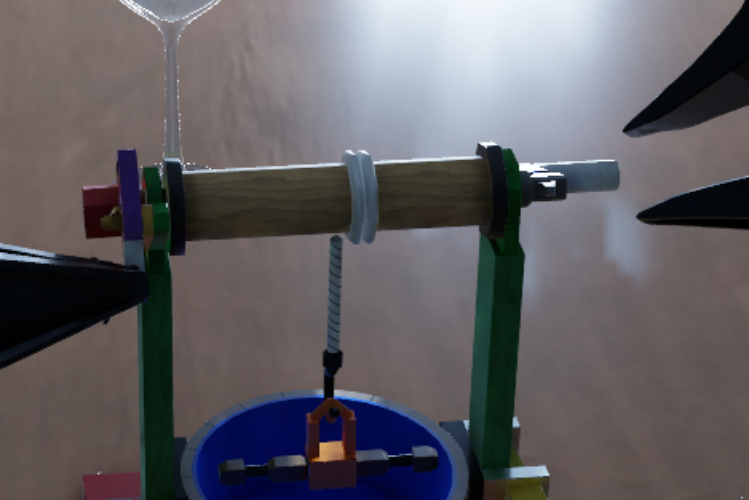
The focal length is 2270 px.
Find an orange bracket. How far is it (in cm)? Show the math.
Pixel: (334, 467)
Opposite edges: (305, 444), (356, 444)
Apparent span = 356 − 305 = 51 px
Physical span ≈ 2.1 cm
Distance from the camera = focal length × physical span / apparent span = 2270 × 2.1 / 51 = 93.5 cm
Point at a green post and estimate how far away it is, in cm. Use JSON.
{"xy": [497, 363], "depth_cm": 91.8}
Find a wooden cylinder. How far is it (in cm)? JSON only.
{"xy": [376, 198], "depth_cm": 87.4}
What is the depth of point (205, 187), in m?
0.876
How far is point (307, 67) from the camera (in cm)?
141.0
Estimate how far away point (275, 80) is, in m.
1.395
